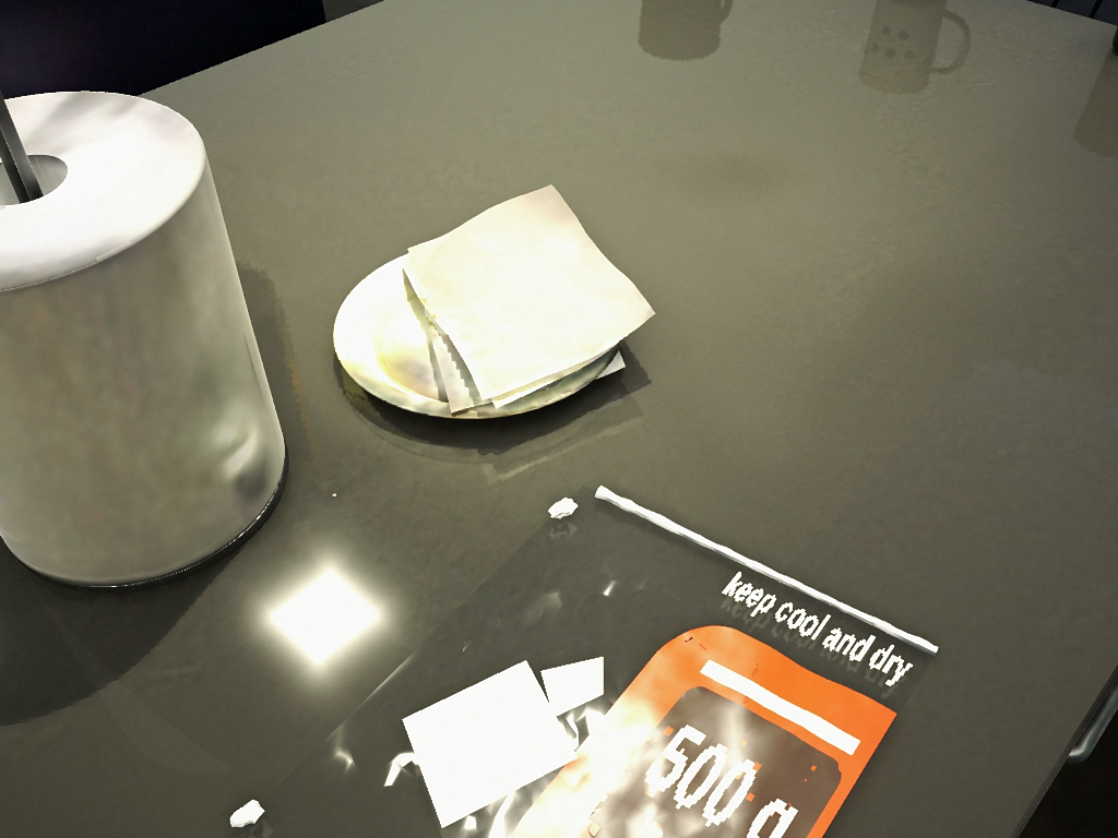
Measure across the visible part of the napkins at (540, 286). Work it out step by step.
Actual size ≈ 13.8 cm
Edges: (432, 340), (603, 256)
Apparent size = √((603 - 432)² + (340 - 256)²) = 191 px
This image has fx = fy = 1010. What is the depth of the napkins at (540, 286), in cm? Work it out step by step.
Distance from the camera = focal length × actual size / apparent size = 1010 × 13.8 / 191 = 73.0 cm
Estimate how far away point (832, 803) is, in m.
0.473
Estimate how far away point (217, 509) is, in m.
0.562
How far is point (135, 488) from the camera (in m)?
0.519
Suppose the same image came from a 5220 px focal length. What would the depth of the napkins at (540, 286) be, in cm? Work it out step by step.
Distance from the camera = focal length × actual size / apparent size = 5220 × 13.8 / 191 = 377.2 cm
